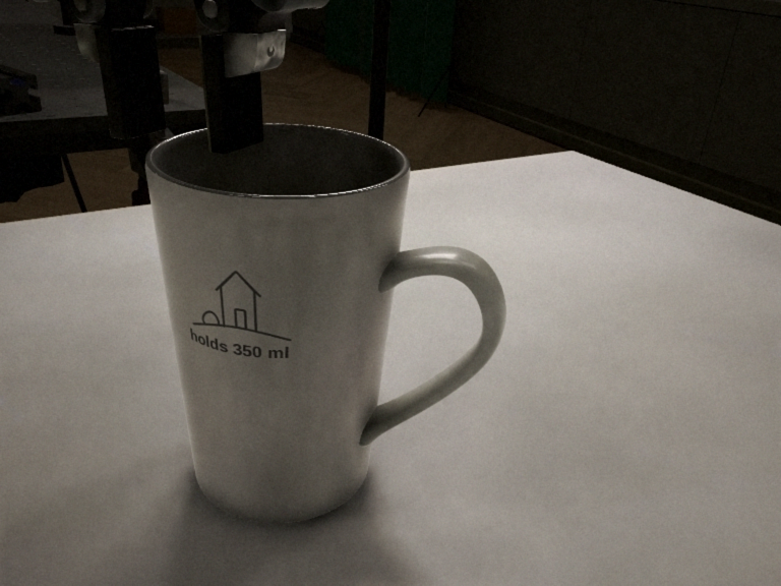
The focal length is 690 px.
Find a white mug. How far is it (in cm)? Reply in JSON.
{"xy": [306, 238], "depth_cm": 19.6}
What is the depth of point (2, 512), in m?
0.25
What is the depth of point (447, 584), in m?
0.23
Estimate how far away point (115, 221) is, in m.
0.50
